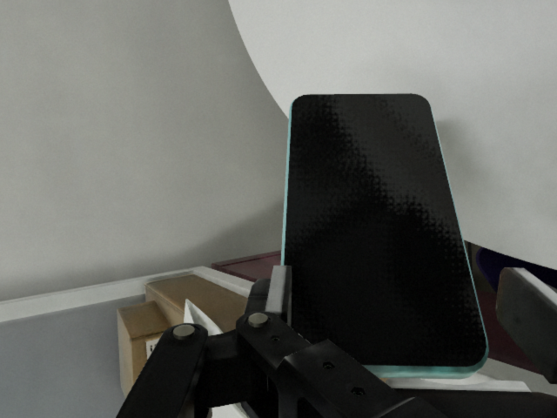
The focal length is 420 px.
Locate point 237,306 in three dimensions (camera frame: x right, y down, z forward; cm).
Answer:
(-4.8, 11.3, 49.0)

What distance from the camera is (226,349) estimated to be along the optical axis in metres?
0.11

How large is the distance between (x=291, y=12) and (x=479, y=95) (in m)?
0.21

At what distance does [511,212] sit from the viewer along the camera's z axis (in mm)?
225

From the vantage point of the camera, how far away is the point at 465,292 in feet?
0.49

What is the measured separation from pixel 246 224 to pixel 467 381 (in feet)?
1.90

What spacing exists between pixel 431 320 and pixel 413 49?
0.630 ft

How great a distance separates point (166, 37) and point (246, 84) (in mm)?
162

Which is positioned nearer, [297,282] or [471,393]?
[471,393]

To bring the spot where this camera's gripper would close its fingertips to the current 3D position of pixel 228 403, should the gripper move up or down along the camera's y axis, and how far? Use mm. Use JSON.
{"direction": "down", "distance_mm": 22}

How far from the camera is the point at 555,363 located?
11.8cm

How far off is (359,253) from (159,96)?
643 mm

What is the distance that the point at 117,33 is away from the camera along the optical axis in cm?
68.9

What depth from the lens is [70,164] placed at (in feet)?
2.15

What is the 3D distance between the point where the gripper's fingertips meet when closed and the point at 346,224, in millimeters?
27

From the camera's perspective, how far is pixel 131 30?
70.0 cm

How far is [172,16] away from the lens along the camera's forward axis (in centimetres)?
73.4

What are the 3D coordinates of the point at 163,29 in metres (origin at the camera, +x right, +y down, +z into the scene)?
(-0.196, -0.306, 0.725)

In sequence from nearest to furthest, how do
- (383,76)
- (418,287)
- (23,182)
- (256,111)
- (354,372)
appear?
(354,372) < (418,287) < (383,76) < (23,182) < (256,111)

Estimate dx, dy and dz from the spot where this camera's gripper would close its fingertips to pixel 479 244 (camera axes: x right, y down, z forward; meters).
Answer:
(0.073, -0.007, 0.079)

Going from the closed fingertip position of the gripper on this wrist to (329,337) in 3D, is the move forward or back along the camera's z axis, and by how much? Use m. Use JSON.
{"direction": "back", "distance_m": 0.022}

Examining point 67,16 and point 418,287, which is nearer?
point 418,287

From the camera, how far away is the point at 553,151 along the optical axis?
204 mm

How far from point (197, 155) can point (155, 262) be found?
20.0cm

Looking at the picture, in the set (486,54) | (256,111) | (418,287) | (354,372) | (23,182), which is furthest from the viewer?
(256,111)

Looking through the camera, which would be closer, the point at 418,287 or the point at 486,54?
the point at 418,287

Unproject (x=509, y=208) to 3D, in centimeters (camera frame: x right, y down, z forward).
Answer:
(12.4, 0.0, 22.6)
